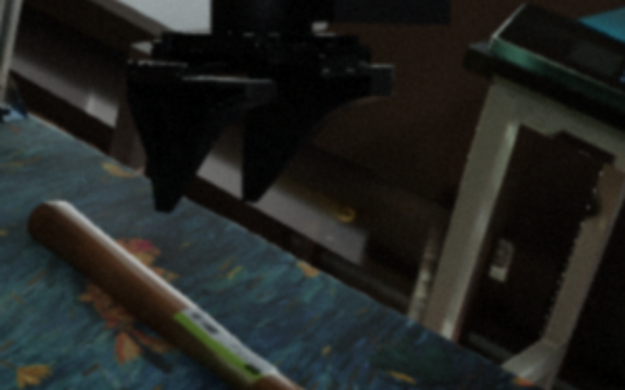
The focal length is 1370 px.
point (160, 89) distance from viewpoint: 0.747m.
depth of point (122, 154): 1.508m.
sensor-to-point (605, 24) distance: 1.866m.
